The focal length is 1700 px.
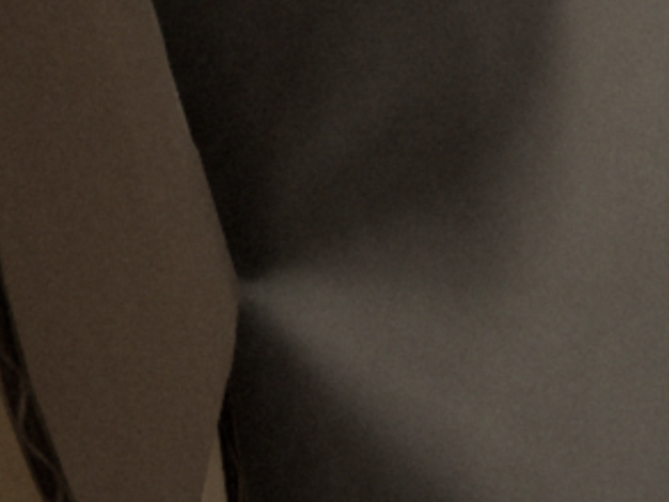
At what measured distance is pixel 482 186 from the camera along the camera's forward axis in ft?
0.292

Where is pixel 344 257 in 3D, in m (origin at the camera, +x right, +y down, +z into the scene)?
(0.001, 0.000, 0.101)

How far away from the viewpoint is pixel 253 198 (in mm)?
108

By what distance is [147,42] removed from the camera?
0.095m

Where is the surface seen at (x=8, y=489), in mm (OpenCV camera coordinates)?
(-27, 20, 143)

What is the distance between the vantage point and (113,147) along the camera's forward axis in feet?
0.270

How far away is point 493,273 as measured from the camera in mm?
90

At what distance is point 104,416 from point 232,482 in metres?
0.029

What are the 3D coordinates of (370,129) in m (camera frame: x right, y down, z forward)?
(0.002, -0.007, 0.096)

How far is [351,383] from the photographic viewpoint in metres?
0.103

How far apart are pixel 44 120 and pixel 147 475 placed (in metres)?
0.017

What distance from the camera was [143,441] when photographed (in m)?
0.077

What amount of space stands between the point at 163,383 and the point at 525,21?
2.5 centimetres

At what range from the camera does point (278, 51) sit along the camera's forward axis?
102 mm

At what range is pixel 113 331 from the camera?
0.076 meters
